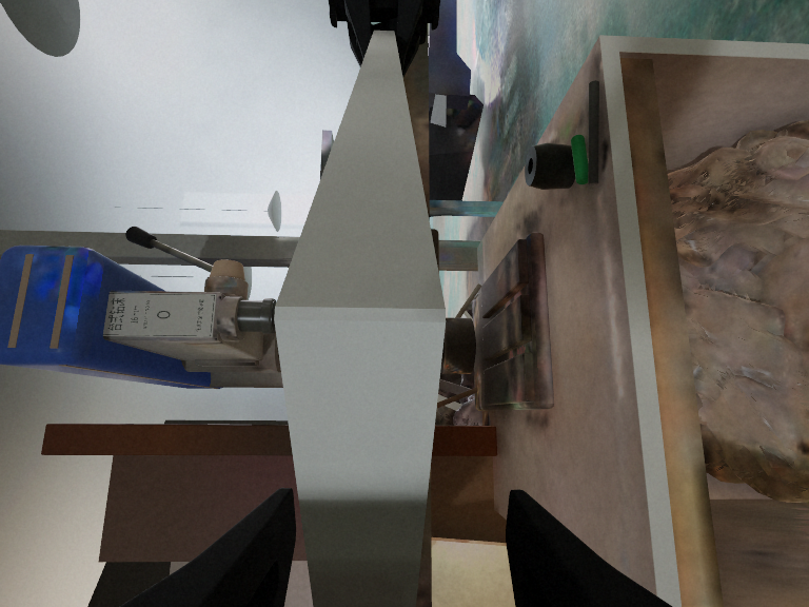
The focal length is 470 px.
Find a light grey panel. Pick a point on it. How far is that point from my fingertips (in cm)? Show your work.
Where the fingertips would meet: pixel (401, 510), depth ≈ 10.9 cm
Light grey panel: pixel (370, 520), depth ≈ 6.9 cm
Ahead = object depth - fingertip depth = 6.9 - 10.9 = -4.0 cm
Right of the fingertips ≈ -0.4 cm
Down from the fingertips ≈ -1.6 cm
Straight-line distance = sqrt(ahead^2 + right^2 + down^2) = sqrt((-4.0)^2 + (-0.4)^2 + (-1.6)^2) = 4.3 cm
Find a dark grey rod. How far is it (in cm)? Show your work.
Location: (595, 171)
Edges: (593, 81), (593, 185)
Apparent size = 185 - 81 = 104 px
Physical size ≈ 10.4 cm
Distance = focal length * physical size / apparent size = 470 * 10.4 / 104 = 47.0 cm
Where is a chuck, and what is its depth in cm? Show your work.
Location: (545, 174)
Edges: (549, 143), (549, 189)
Apparent size = 189 - 143 = 46 px
Physical size ≈ 5.0 cm
Distance = focal length * physical size / apparent size = 470 * 5.0 / 46 = 51.1 cm
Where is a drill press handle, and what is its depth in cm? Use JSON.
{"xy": [133, 234], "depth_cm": 76.1}
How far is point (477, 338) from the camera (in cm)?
96.2
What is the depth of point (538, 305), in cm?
61.2
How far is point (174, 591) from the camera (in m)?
0.065
